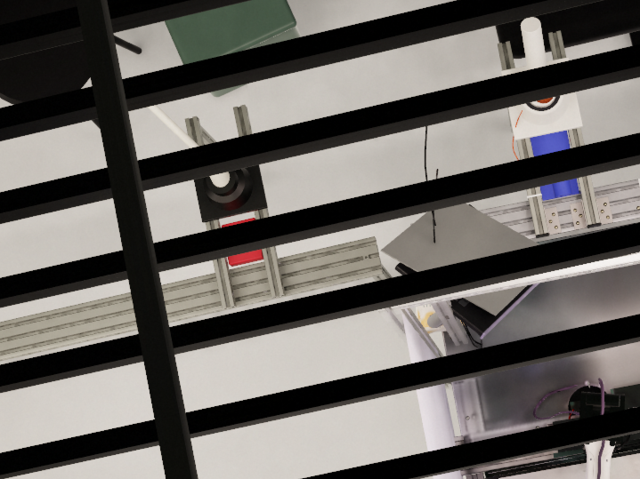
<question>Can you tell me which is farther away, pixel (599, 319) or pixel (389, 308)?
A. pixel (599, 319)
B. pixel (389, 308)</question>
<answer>A</answer>
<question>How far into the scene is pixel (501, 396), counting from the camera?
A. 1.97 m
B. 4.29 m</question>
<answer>B</answer>
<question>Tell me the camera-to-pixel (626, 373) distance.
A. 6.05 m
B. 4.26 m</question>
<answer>B</answer>
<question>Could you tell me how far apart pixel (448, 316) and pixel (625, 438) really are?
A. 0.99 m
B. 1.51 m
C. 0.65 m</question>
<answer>C</answer>
